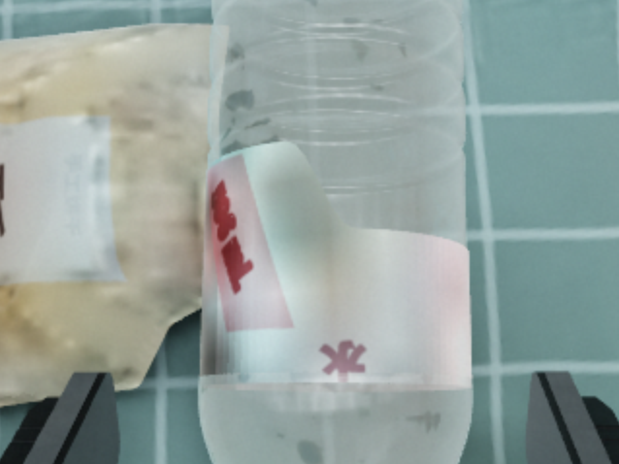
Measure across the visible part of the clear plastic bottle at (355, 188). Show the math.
Real size ≈ 6.1 cm
Edges: (206, 188), (465, 188)
Size in the image = 465 − 206 = 259 px
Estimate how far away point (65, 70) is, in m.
0.237
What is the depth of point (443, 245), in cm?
19.8
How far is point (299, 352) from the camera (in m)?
0.184
